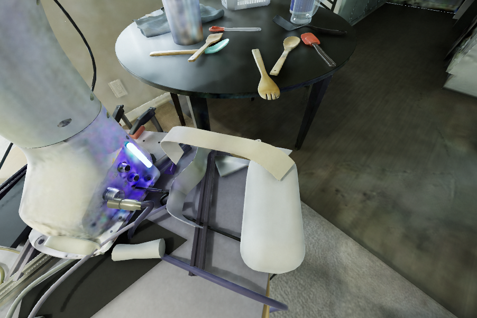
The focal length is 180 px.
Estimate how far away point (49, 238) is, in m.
0.25
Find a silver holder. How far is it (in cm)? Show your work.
Pixel: (183, 8)
Opposite edges: (166, 17), (200, 14)
Size in the image = √((200 - 166)² + (17 - 14)²) = 34 px
Physical size ≈ 12.8 cm
Depth = focal length × physical size / size in the image = 180 × 12.8 / 34 = 67.8 cm
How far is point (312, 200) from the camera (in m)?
1.10
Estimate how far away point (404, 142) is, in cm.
135.3
